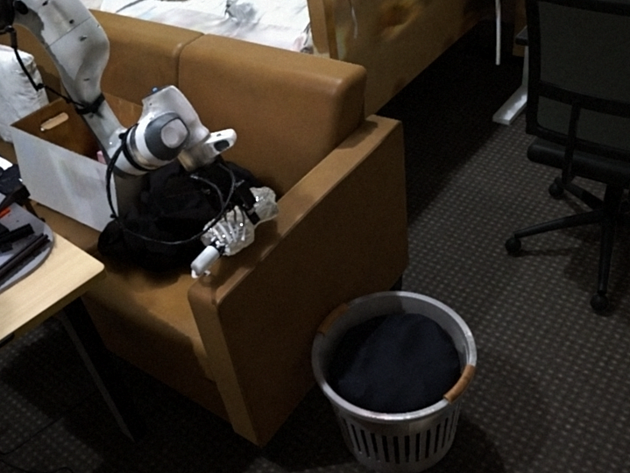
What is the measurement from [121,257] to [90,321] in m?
0.26

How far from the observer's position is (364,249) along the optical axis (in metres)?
1.92

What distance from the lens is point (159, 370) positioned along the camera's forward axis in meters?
1.95

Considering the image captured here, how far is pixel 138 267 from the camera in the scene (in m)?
1.93

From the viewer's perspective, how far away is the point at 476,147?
9.611 ft

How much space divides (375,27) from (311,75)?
1.987ft

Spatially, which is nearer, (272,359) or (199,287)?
(199,287)

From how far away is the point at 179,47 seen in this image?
2046 mm

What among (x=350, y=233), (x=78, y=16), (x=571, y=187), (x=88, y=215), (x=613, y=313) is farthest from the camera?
(x=571, y=187)

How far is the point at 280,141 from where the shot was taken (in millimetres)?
1872

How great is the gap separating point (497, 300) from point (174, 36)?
1.34 m

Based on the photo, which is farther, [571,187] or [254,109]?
[571,187]

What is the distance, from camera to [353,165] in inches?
68.24

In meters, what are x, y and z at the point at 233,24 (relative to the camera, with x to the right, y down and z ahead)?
(-0.305, -0.793, 2.538)

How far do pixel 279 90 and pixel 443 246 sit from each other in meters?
0.96

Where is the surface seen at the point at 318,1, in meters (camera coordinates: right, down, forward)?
(0.010, -0.686, 1.988)

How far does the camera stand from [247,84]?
1.90 metres
